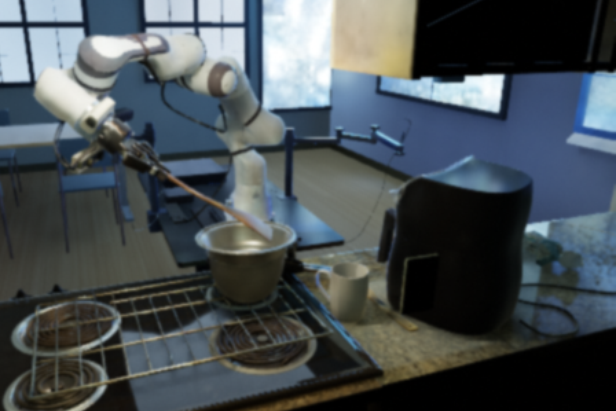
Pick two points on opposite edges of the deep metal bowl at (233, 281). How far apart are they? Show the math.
Actual size ≈ 16.2 cm
Edges: (213, 276), (281, 274)
Size in the image = sqrt((281 - 213)^2 + (276 - 274)^2) = 68 px
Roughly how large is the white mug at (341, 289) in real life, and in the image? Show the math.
Actual size ≈ 14.2 cm
Edges: (341, 262), (341, 321)
Size in the image = 321 - 262 = 59 px
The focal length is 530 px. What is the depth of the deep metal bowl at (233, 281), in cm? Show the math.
Depth = focal length * actual size / size in the image = 530 * 16.2 / 68 = 126.3 cm
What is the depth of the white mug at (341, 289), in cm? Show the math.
Depth = focal length * actual size / size in the image = 530 * 14.2 / 59 = 127.6 cm
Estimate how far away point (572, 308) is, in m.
1.328
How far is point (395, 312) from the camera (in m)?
1.296
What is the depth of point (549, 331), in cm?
122.6
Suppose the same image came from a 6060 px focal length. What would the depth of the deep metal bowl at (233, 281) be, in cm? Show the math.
Depth = focal length * actual size / size in the image = 6060 * 16.2 / 68 = 1443.7 cm
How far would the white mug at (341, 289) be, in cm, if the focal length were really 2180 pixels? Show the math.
Depth = focal length * actual size / size in the image = 2180 * 14.2 / 59 = 524.7 cm
